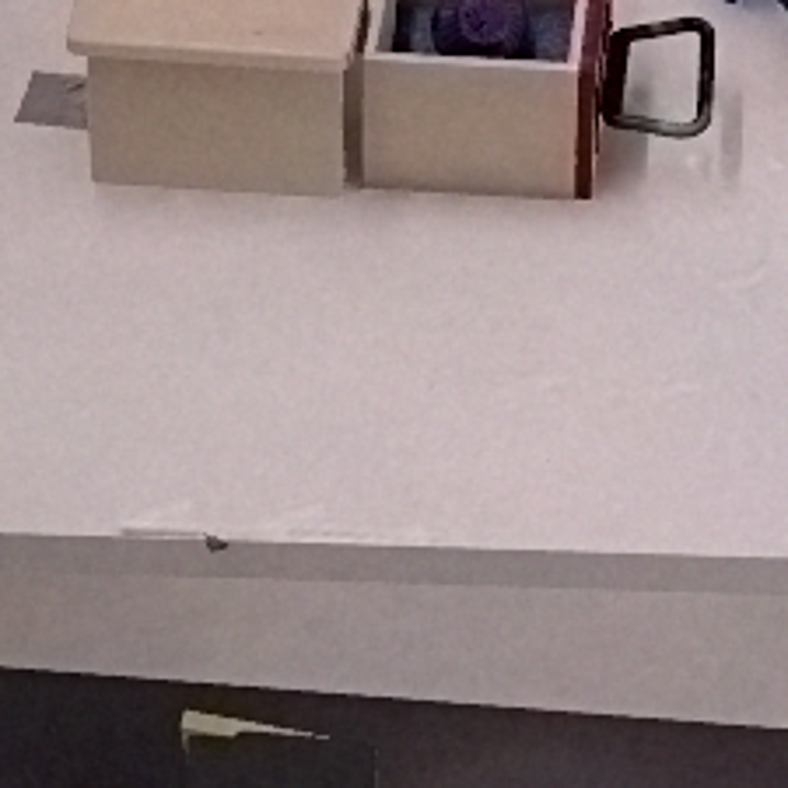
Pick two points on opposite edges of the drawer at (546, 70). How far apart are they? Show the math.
Actual span: about 19.4 cm
Edge pixels: (364, 60), (714, 80)
Span in pixels = sqrt((714 - 364)^2 + (80 - 60)^2) = 351 px
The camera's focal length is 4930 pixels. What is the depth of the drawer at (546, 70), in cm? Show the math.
Distance = focal length * actual span / span in pixels = 4930 * 19.4 / 351 = 272.5 cm
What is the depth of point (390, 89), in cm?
260.0
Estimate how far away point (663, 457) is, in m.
2.50
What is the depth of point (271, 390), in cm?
251.1
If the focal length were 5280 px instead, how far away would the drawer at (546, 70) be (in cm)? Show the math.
Distance = focal length * actual span / span in pixels = 5280 * 19.4 / 351 = 291.8 cm
